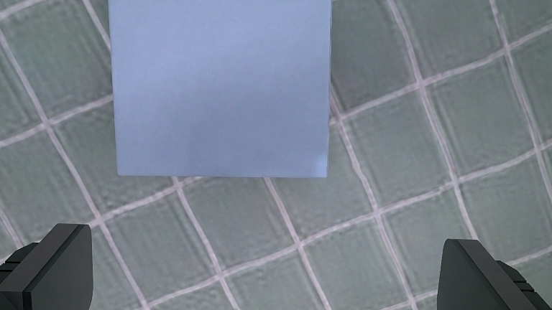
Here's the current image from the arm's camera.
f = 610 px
Depth check: is point 366,64 in front of point 470,298 from the camera's point of view? Return JSON.
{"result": false}
Depth check: is point 262,172 in front of point 453,49 from the camera's point of view? Return JSON.
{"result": true}
From this vantage point, how far off is point 359,54? Report lengths in inches. Return JSON.
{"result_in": 10.1}
How far from point 366,64 is point 262,172? Report lengths in inches. Return JSON.
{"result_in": 3.5}
